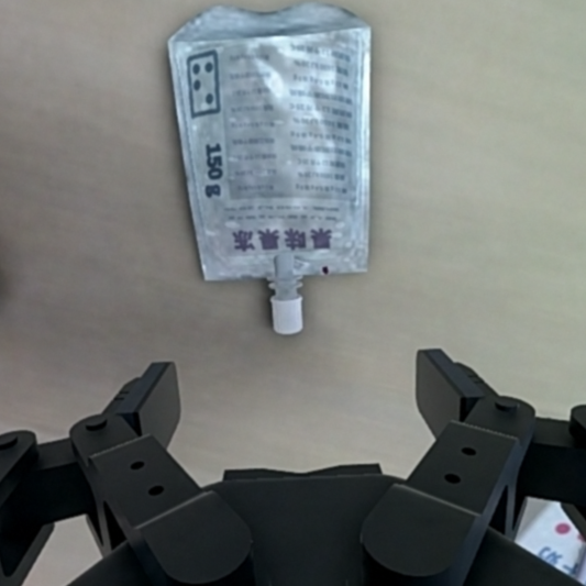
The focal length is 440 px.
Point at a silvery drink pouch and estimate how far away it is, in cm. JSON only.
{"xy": [282, 123], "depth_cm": 17.7}
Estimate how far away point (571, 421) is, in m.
0.10
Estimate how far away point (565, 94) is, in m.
0.20
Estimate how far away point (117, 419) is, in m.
0.11
